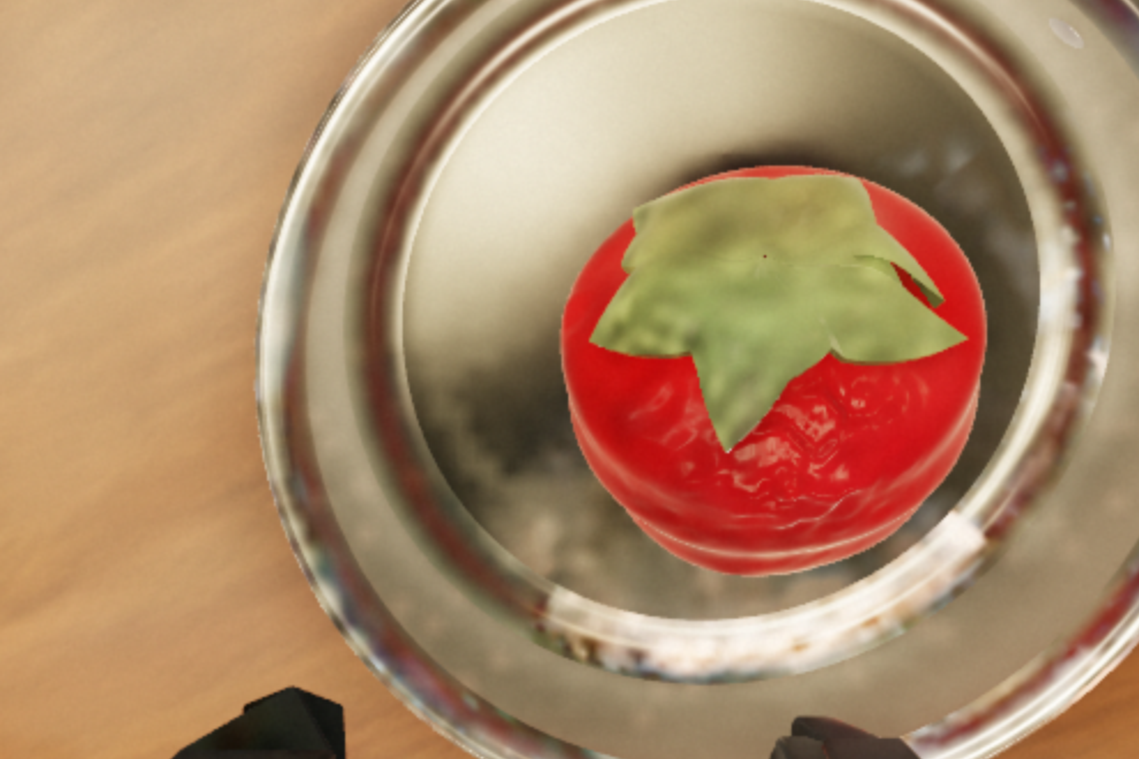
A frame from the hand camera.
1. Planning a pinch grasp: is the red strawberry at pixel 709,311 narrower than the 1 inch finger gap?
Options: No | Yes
No
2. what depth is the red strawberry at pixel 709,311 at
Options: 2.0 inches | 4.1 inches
4.1 inches
